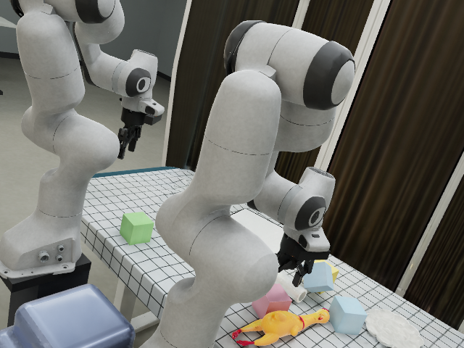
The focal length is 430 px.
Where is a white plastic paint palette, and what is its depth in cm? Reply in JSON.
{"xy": [409, 337], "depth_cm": 122.6}
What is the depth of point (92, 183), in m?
1.603
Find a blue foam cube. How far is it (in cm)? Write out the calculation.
Location: (341, 316)
Opposite edges: (345, 333), (349, 297)
Size in the image = √((349 − 345)² + (333 − 297)²) = 36 px
True size ≈ 10.0 cm
Depth = focal length × true size ÷ size in the image = 430 × 10.0 ÷ 36 = 119.4 cm
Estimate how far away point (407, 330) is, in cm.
126.9
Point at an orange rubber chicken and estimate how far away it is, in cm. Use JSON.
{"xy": [276, 322], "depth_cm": 106.3}
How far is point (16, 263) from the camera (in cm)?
101.6
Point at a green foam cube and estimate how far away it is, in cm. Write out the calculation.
Location: (136, 230)
Opposite edges: (119, 230), (153, 226)
Size in the image = √((153 − 119)² + (230 − 226)²) = 34 px
True size ≈ 11.0 cm
Depth = focal length × true size ÷ size in the image = 430 × 11.0 ÷ 34 = 139.1 cm
